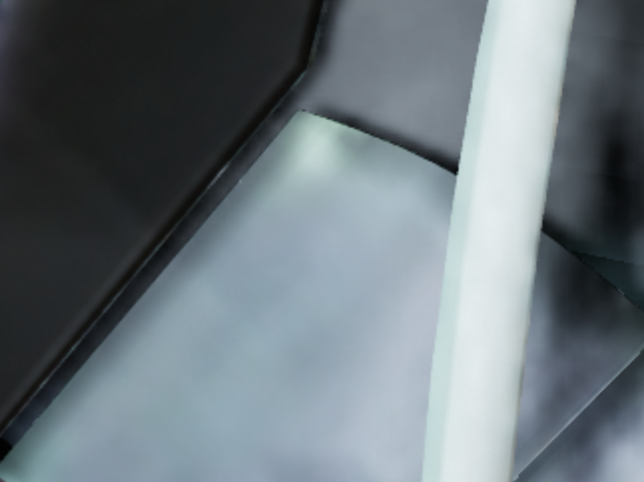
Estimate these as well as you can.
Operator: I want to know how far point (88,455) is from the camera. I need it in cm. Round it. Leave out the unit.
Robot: 12
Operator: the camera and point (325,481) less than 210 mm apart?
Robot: Yep
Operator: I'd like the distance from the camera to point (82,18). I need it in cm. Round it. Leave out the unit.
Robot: 11
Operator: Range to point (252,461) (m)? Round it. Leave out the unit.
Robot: 0.12
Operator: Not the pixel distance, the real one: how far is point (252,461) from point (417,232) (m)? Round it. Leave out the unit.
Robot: 0.02
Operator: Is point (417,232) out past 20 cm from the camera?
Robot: Nope
